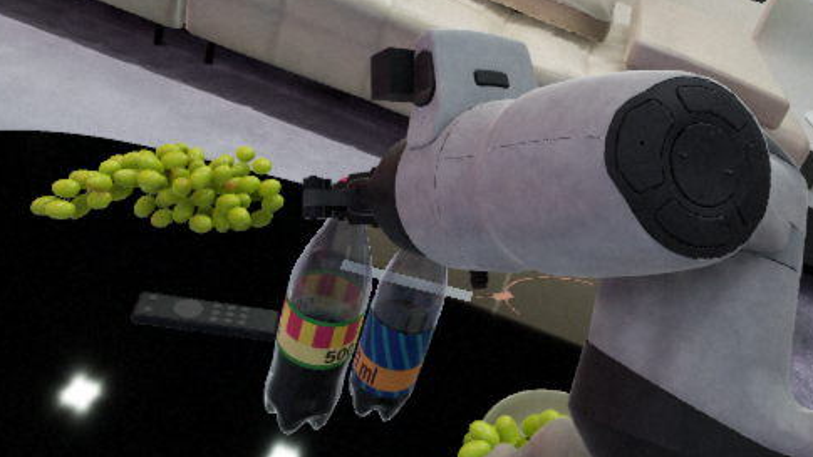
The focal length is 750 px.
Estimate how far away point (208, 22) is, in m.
2.011
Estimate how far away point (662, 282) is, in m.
0.335
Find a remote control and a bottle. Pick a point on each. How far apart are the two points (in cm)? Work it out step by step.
Remote control: pixel (144, 312), depth ≈ 73.5 cm
Bottle: pixel (304, 380), depth ≈ 59.4 cm
Gap across the image ≈ 19.8 cm
Depth gap = 73.5 - 59.4 = 14.1 cm
Straight-line distance = sqrt(gap across the image^2 + depth gap^2) = sqrt(19.8^2 + 14.1^2) = 24.3 cm
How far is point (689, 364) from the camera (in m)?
0.320
